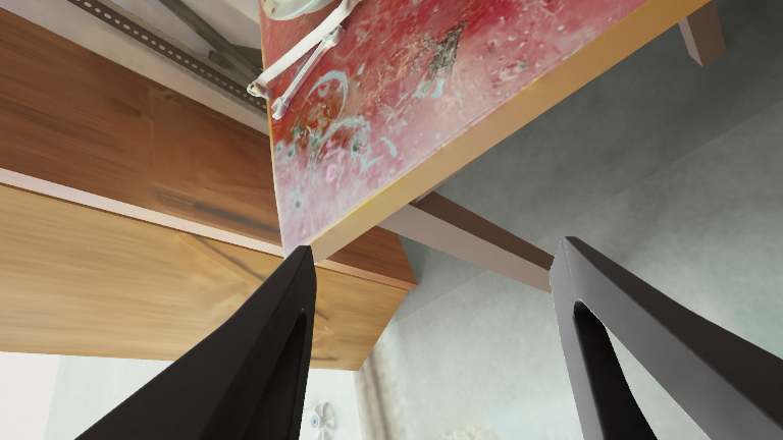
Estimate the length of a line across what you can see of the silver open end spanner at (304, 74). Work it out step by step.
True span ≈ 13.9 cm
Edge pixels: (272, 117), (341, 25)
Apparent span = √((341 − 272)² + (117 − 25)²) = 115 px
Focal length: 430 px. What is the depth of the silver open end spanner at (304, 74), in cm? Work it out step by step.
Distance from the camera = focal length × true span / apparent span = 430 × 13.9 / 115 = 52.0 cm
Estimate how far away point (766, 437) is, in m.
0.048
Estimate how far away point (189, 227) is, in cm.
85.8
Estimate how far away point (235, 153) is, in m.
1.095
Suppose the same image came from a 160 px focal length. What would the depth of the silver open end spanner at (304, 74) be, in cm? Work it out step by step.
Distance from the camera = focal length × true span / apparent span = 160 × 13.9 / 115 = 19.3 cm
